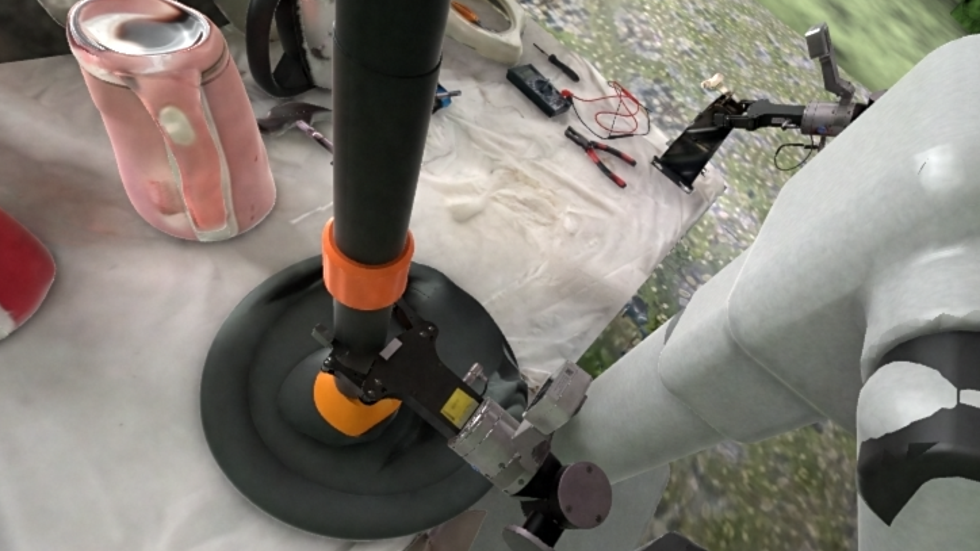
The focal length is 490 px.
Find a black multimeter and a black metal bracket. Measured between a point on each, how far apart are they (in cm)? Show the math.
Black multimeter: at (547, 104), depth ≈ 102.3 cm
Black metal bracket: at (699, 144), depth ≈ 97.2 cm
Gap across the image ≈ 31.8 cm
Depth gap = 102.3 − 97.2 = 5.1 cm
Distance = √(gap across the image² + depth gap²) = √(31.8² + 5.1²) = 32.2 cm
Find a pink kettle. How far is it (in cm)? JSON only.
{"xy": [168, 159], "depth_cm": 54.2}
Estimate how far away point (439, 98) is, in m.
0.859
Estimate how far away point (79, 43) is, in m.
0.452
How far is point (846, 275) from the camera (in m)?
0.315
